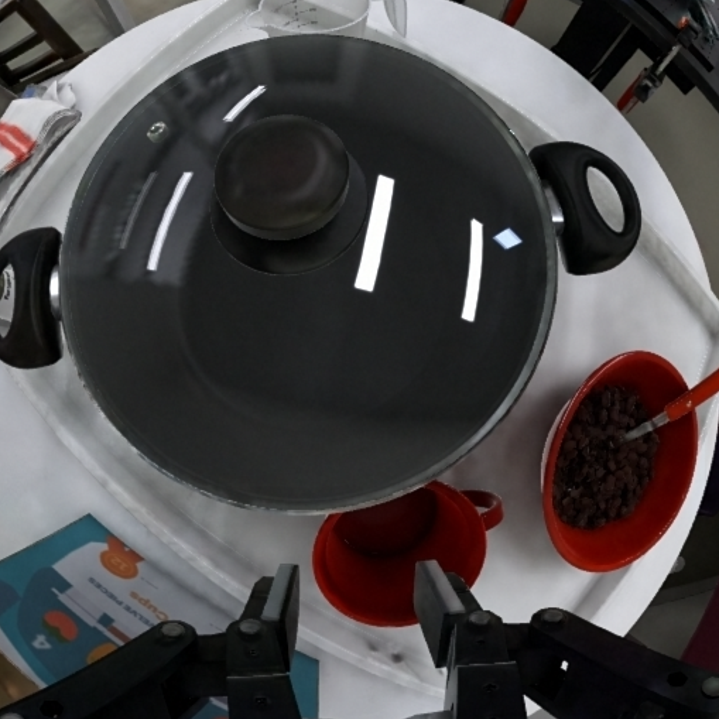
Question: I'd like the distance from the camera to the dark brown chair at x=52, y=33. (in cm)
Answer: 32.6cm

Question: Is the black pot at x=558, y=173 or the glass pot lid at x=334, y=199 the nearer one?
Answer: the glass pot lid

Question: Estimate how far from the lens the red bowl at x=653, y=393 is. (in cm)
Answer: 24.5cm

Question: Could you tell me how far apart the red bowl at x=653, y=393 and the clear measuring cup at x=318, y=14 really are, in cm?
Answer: 42.2cm

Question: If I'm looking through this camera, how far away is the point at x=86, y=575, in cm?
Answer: 18.5cm

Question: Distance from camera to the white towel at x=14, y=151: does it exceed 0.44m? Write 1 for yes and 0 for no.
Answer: 0

